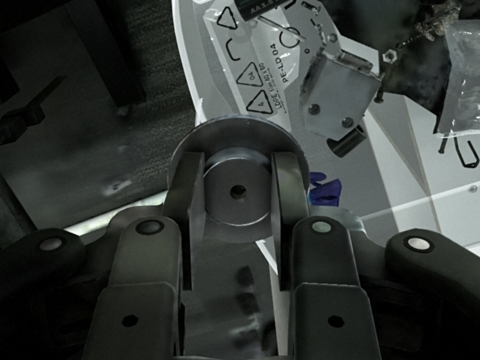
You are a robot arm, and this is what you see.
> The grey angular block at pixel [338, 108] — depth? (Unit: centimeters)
Approx. 22.2 centimeters.
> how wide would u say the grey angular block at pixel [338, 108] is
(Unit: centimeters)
Approx. 3.3 centimeters.
